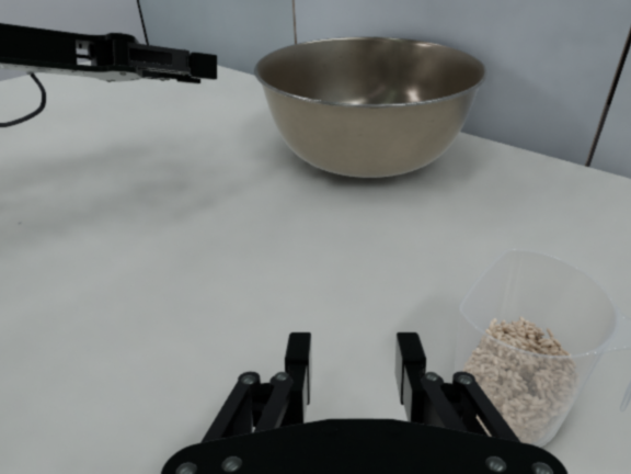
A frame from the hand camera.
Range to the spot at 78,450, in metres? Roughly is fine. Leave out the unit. 0.24
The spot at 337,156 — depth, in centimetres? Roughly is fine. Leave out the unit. 40
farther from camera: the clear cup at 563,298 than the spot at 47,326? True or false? false
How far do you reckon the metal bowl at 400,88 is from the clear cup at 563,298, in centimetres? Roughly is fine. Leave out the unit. 37
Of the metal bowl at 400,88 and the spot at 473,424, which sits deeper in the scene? metal bowl at 400,88
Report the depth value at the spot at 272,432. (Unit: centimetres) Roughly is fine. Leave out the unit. 12
